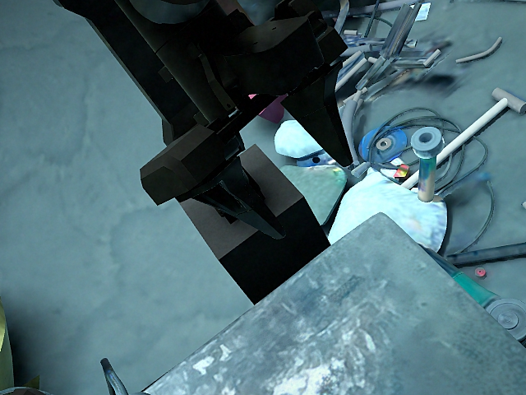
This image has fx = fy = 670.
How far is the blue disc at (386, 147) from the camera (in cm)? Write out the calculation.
Real size ≈ 8.8 cm
Opposite edges: (370, 158), (405, 135)
Size in pixels = sqrt((405 - 370)^2 + (158 - 135)^2) = 42 px
Depth = focal length * real size / size in pixels = 670 * 8.8 / 42 = 140.4 cm
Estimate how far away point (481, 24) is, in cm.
151.1
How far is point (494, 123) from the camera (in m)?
1.331
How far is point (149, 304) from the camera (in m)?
1.373
